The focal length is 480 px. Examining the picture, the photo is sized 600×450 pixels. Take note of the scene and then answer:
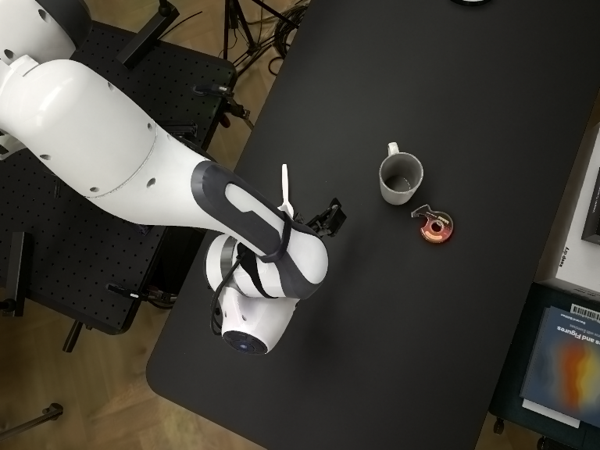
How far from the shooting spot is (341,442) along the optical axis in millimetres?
981

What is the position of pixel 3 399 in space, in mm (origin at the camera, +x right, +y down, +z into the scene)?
(-1151, 678, 1867)

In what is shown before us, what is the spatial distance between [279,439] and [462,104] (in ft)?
2.732

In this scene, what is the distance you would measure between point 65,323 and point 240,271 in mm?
1537

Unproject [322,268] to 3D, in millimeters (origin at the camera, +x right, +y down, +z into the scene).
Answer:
(30, 58, 647)

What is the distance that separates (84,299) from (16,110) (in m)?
0.745

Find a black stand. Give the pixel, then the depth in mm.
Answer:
(251,51), 1902 mm

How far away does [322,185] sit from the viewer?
3.586 feet

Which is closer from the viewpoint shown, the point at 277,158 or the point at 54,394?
the point at 277,158

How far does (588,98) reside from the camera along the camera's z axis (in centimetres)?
105.5

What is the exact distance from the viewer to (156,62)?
46.45 inches

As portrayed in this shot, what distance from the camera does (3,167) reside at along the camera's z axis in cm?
117.8

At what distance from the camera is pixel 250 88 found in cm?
199.4

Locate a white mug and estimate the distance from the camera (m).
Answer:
(394, 170), 1.038 m

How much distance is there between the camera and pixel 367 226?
1.061m

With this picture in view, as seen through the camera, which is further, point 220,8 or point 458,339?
point 220,8

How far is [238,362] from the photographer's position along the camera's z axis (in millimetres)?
1039

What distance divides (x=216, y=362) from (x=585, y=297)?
38.10 inches

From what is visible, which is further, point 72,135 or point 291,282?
point 291,282
